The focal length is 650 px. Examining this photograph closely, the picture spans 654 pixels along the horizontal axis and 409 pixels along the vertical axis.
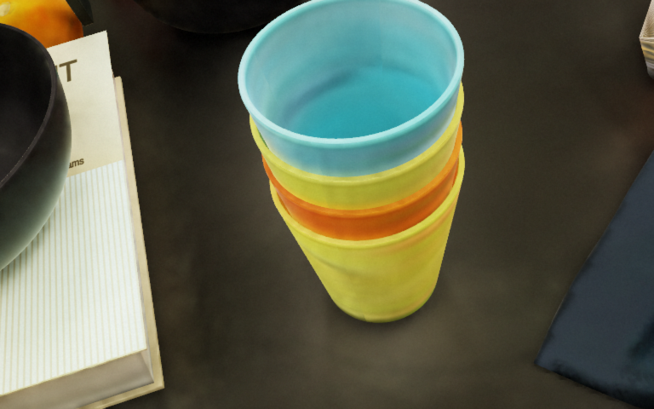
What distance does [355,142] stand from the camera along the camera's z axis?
0.199m

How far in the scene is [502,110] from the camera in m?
0.389

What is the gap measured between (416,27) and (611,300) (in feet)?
0.512

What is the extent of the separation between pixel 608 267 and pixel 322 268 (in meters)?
0.139

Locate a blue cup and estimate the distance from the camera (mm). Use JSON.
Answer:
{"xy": [323, 121], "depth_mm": 280}

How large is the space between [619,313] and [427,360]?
89 millimetres

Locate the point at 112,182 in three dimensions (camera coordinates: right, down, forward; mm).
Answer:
(-113, -11, 345)

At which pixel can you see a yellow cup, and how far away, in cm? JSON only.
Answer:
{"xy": [338, 195], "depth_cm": 22.2}

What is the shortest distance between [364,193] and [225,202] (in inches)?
6.76

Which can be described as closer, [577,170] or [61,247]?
[61,247]

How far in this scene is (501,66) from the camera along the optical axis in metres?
0.413

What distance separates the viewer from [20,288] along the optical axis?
0.310 metres

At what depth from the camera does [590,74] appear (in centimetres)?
39.7

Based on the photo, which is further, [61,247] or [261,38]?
[61,247]

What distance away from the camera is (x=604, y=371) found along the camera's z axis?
0.920 ft

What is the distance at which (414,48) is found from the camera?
251 millimetres

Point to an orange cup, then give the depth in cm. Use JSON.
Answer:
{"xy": [345, 229], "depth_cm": 23.9}

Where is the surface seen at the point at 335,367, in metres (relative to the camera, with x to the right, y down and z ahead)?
(0.004, 0.076, 0.303)

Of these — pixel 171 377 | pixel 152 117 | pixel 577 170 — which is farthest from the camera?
pixel 152 117

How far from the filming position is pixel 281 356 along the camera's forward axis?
311 mm
